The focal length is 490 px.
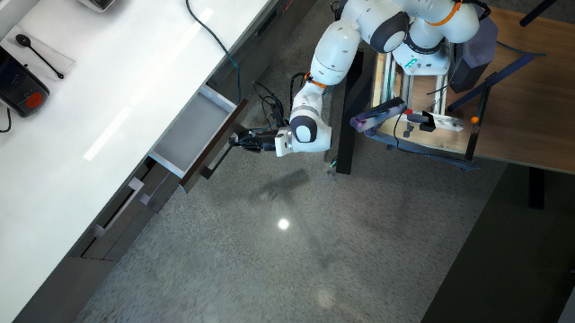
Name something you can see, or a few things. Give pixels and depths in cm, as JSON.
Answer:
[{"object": "white rectangular sheet", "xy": [30, 59], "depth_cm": 154.2}, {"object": "black coffee scoop", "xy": [24, 42], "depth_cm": 153.4}]

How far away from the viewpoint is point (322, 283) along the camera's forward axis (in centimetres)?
235.3

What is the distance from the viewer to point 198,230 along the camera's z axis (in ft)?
7.668

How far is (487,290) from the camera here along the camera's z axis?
244.8 cm

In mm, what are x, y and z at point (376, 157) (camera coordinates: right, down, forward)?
(466, -21, 2532)

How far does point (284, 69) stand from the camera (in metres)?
2.578

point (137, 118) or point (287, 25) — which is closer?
point (137, 118)

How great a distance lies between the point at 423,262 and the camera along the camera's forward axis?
2439 millimetres

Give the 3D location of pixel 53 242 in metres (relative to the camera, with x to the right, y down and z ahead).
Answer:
(-0.689, 0.239, 1.431)

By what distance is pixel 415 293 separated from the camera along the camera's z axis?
2.399m

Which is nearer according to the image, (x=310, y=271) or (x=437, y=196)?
(x=310, y=271)

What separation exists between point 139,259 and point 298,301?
775 mm

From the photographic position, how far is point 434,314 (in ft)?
7.835

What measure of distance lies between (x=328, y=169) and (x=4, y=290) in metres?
1.532

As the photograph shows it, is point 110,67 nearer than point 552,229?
Yes

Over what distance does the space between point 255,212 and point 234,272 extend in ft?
0.996

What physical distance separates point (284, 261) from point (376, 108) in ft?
4.028

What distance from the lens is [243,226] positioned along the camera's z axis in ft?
7.769
